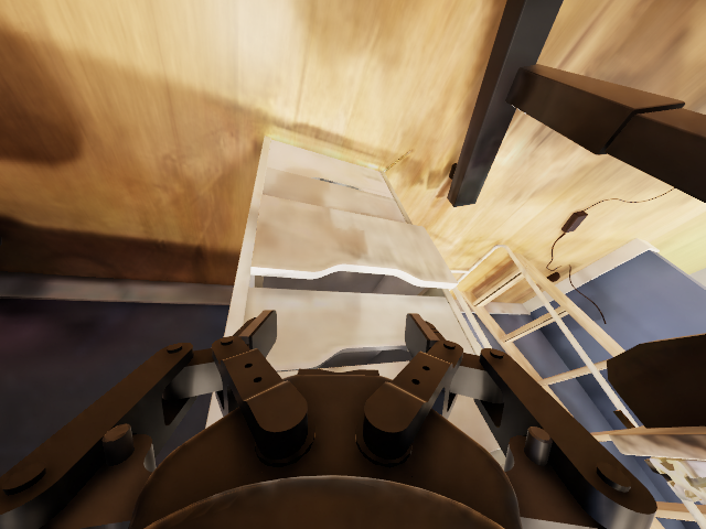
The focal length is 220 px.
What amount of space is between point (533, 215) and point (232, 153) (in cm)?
124.1

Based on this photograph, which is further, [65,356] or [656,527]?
[656,527]

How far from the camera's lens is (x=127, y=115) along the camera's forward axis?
0.506 m

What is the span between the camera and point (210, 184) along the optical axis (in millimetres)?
659

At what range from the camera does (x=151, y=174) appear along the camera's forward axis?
611 mm

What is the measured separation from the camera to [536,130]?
70.0 cm

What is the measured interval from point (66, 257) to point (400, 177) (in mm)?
1202

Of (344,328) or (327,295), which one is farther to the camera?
(327,295)

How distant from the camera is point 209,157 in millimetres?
601

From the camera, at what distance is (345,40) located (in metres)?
0.471

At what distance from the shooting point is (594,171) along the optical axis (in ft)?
2.858

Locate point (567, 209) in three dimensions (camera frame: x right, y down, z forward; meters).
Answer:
(1.004, -0.256, 1.025)

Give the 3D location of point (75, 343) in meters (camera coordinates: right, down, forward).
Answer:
(-0.925, 0.263, 0.731)

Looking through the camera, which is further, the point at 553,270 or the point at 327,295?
the point at 553,270

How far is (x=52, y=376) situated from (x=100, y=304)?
0.814ft

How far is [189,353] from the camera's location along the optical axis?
0.296 feet
